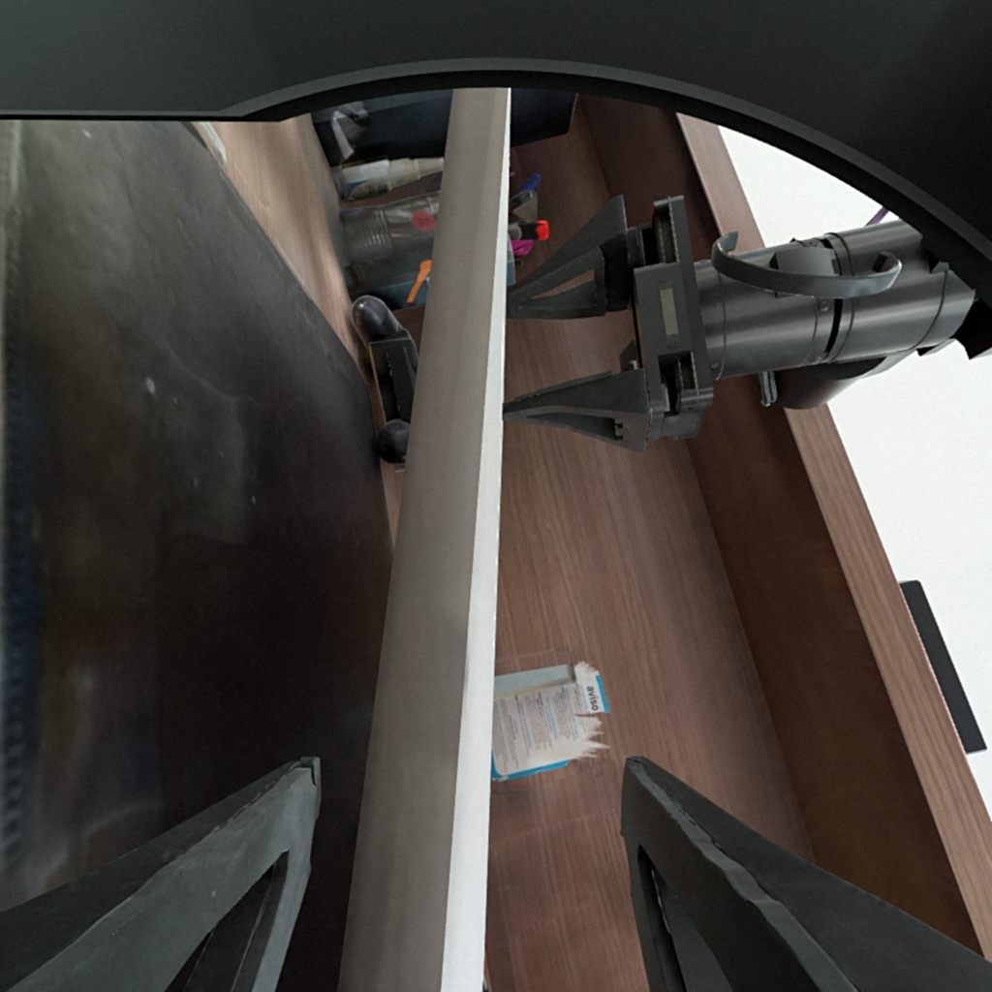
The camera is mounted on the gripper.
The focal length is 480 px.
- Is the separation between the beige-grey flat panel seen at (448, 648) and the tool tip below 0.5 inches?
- No
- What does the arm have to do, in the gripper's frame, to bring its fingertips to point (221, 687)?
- 2.9 inches to the left, 0.4 inches down and 1.9 inches forward
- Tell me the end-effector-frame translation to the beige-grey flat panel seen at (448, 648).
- 0.2 inches to the left, 0.9 inches up and 0.4 inches forward
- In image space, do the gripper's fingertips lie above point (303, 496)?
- No
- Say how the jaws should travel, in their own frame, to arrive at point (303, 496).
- 3.4 inches to the left, 1.1 inches up and 5.8 inches forward
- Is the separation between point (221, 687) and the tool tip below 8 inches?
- Yes
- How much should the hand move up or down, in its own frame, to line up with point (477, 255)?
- 4.2 inches up
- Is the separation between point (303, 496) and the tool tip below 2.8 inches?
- No
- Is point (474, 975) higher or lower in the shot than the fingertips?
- Lower
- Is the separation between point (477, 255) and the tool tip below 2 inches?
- No
